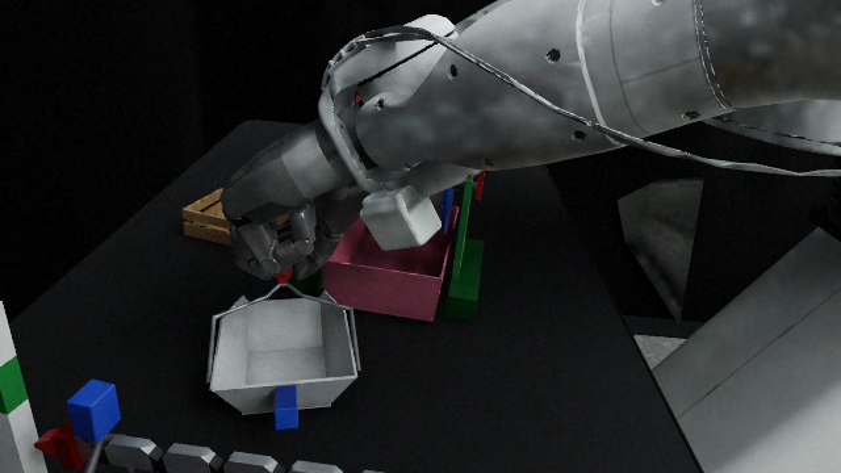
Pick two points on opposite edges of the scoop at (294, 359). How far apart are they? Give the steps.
True span ≈ 12.1 cm
Endpoints: (228, 309), (340, 394)
Span in the image = sqrt((340 - 228)^2 + (394 - 309)^2) = 141 px
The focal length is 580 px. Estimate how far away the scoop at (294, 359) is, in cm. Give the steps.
Distance = focal length * true span / span in the image = 580 * 12.1 / 141 = 49.8 cm
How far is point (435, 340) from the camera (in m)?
0.563
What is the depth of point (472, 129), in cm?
32.1
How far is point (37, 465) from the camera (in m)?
0.248
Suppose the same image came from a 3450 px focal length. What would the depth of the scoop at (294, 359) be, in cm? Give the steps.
Distance = focal length * true span / span in the image = 3450 * 12.1 / 141 = 296.1 cm
